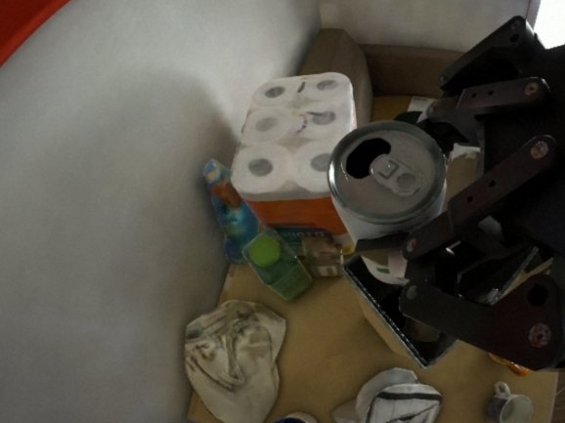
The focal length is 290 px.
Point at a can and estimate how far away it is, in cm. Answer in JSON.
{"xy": [371, 202], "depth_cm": 12.2}
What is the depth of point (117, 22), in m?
0.297
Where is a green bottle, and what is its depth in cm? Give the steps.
Position in the image: (295, 280)
Edge pixels: (260, 279), (294, 252)
Size in pixels = sqrt((294 - 260)^2 + (279 - 252)^2) = 43 px
Actual size: about 8.2 cm
Depth = focal length * actual size / size in pixels = 290 * 8.2 / 43 = 55.3 cm
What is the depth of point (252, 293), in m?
0.684
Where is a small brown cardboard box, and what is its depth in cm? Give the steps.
Position in the image: (325, 250)
Edge pixels: (305, 257), (343, 255)
Size in pixels = sqrt((343 - 305)^2 + (257 - 255)^2) = 38 px
Actual size: about 7.9 cm
Depth = focal length * actual size / size in pixels = 290 * 7.9 / 38 = 60.3 cm
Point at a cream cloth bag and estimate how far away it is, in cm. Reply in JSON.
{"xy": [226, 344], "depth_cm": 54.4}
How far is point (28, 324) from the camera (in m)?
0.228
